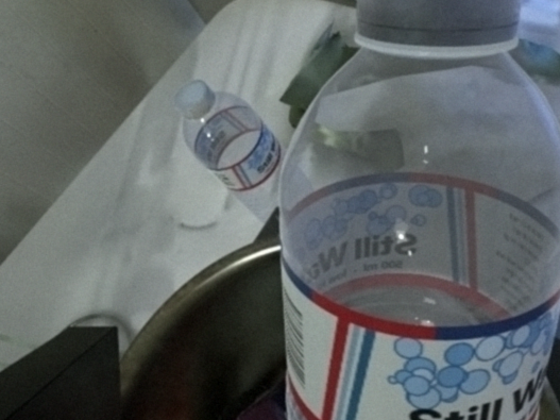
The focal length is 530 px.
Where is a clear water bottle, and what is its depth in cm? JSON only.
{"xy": [409, 308], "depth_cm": 9.1}
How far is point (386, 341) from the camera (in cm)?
9.4
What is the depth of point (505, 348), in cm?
9.6
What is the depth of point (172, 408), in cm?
20.8
